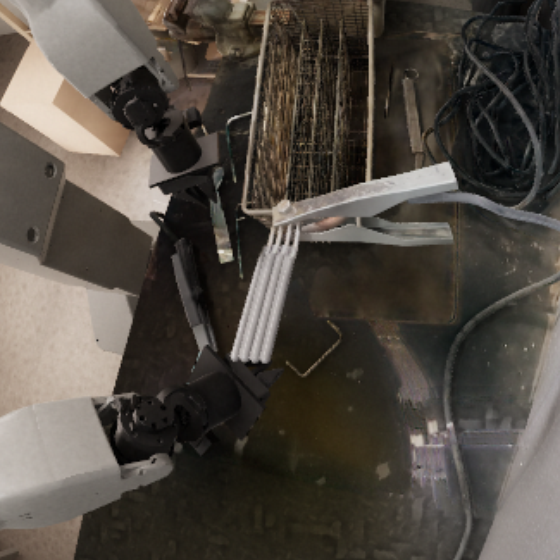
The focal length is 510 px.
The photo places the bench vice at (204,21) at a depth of 81.5 centimetres.
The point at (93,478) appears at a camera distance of 39.3 centimetres.
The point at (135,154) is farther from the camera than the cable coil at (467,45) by 162.1 centimetres.
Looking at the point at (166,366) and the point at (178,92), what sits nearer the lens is the point at (166,366).
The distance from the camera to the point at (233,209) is 80.2 centimetres.
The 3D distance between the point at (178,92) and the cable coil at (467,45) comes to 189.6 centimetres.
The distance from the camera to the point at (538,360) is 63.6 centimetres.
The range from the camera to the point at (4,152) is 71.3 centimetres.
